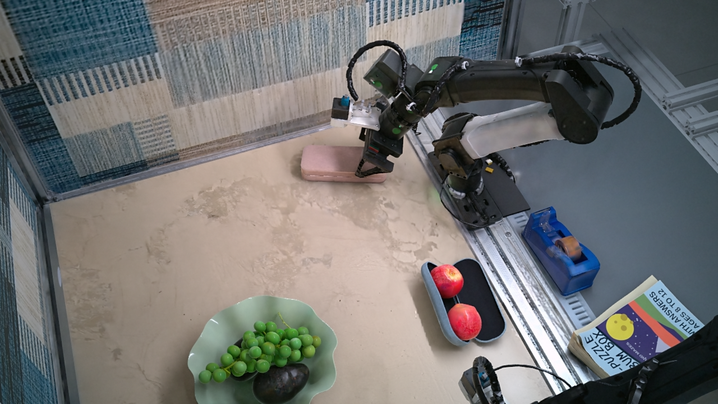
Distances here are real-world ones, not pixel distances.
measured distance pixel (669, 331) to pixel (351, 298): 0.52 metres.
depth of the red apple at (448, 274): 1.30 metres.
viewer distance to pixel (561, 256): 1.31 metres.
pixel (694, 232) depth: 1.42 metres.
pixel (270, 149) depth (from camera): 1.58 metres.
